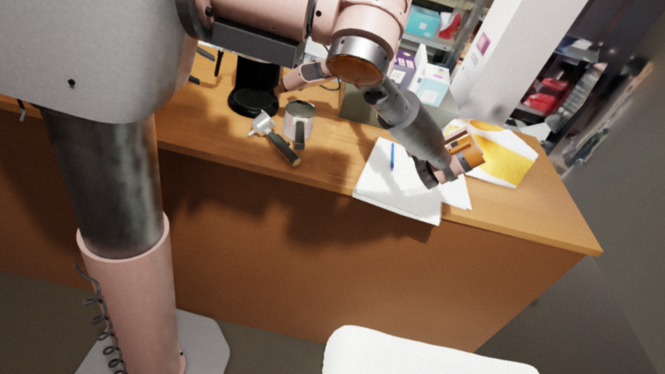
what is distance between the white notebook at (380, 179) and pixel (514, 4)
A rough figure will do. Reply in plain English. The Euclidean distance from the white notebook at (380, 179) to pixel (514, 4) measures 63 cm.
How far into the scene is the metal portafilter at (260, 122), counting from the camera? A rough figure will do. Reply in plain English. The z-distance from the camera to the metal portafilter at (260, 122) is 99 cm.
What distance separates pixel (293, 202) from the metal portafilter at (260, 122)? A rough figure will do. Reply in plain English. The distance of pixel (293, 202) from the metal portafilter at (260, 122) is about 24 cm.
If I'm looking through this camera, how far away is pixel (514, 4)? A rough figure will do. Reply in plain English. Pixel (514, 4) appears at a camera distance of 103 cm.
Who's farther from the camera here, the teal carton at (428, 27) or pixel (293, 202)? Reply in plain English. Between the teal carton at (428, 27) and pixel (293, 202), the more distant from the lens is the teal carton at (428, 27).
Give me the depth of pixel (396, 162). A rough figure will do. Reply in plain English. Measured from the camera, pixel (396, 162) is 107 cm away.
